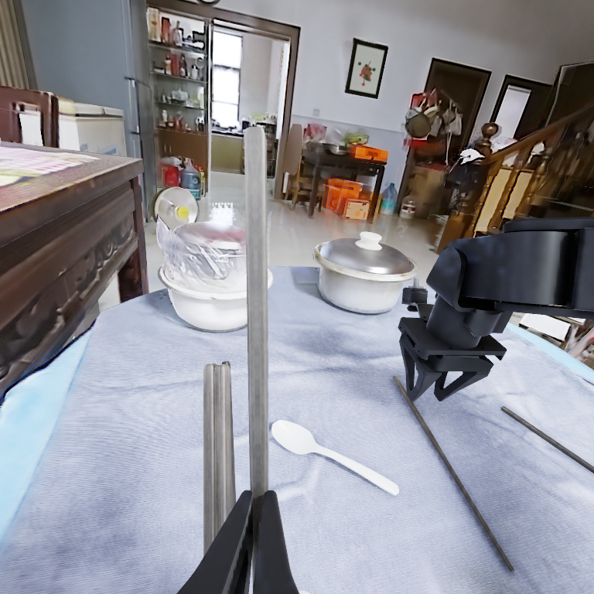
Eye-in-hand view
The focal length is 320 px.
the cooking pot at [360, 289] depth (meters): 0.644
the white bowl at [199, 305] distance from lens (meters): 0.504
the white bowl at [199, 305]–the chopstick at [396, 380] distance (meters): 0.323
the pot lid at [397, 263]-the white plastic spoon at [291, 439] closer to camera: white plastic spoon
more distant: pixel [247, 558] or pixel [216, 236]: pixel [216, 236]
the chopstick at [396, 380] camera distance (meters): 0.487
